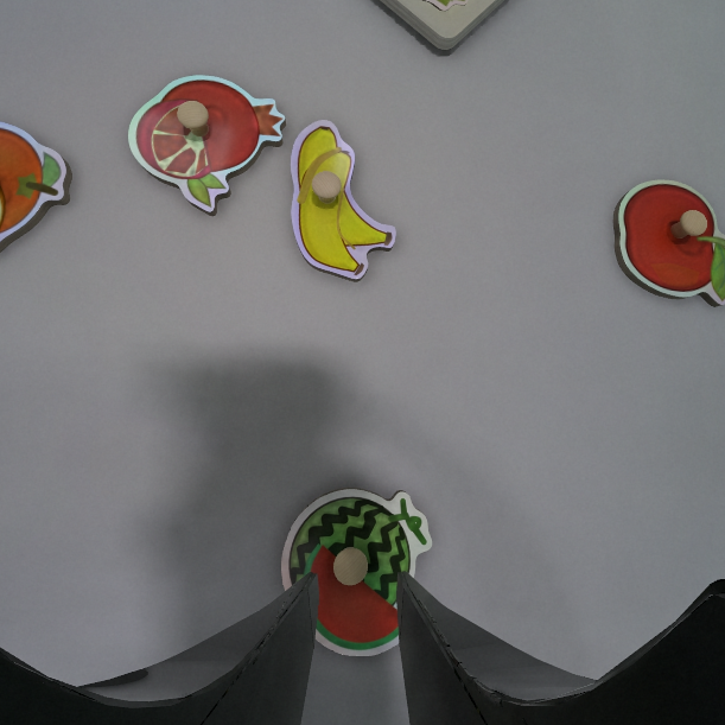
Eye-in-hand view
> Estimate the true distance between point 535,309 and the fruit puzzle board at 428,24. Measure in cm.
Approximately 15.4 centimeters.
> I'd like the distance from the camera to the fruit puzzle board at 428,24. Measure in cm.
Approximately 17.1 centimeters.
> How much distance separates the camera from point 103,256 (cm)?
Approximately 15.2 centimeters.
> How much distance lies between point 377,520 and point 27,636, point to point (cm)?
Approximately 13.7 centimeters.
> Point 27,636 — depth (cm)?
Approximately 13.0 centimeters.
